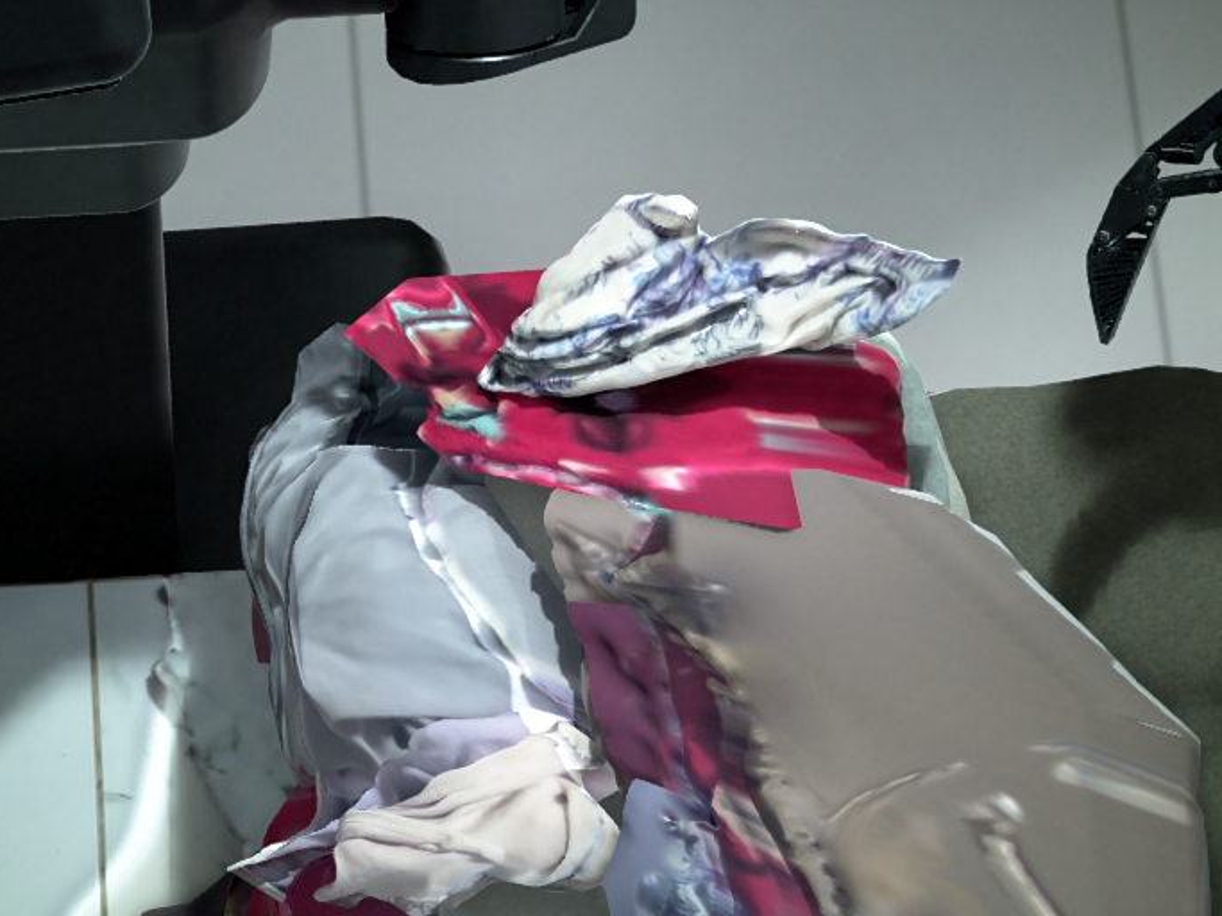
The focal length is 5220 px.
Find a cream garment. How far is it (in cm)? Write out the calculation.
Location: (446, 857)
Endpoints: (339, 906), (590, 798)
Span in pixels = sqrt((590 - 339)^2 + (906 - 798)^2) = 273 px
Real span: about 12.9 cm
Distance = focal length * real span / span in pixels = 5220 * 12.9 / 273 = 246.7 cm
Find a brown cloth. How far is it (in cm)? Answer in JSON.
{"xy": [1009, 755], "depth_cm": 243.9}
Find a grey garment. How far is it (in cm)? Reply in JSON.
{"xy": [417, 589], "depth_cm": 246.2}
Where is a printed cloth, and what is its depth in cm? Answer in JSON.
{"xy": [621, 287], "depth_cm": 248.0}
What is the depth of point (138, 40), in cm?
232.9
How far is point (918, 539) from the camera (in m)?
2.491
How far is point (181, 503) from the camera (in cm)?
371.0
